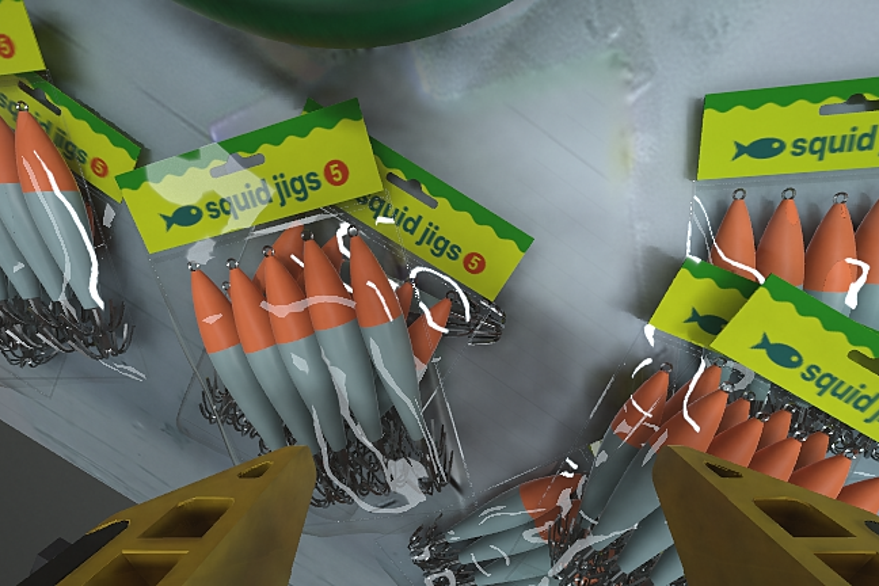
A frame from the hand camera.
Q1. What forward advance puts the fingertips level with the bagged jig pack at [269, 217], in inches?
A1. Approximately 2.3in.

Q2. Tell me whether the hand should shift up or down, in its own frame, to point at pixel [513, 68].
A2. Up.

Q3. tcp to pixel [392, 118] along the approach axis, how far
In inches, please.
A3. Approximately 4.0in.

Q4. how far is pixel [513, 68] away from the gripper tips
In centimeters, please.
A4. Approximately 13.9cm.

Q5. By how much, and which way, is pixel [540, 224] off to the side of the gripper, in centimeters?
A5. Right 2.8cm.

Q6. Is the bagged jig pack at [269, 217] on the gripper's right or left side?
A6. Left.

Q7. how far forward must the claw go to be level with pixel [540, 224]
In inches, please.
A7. Approximately 3.3in.

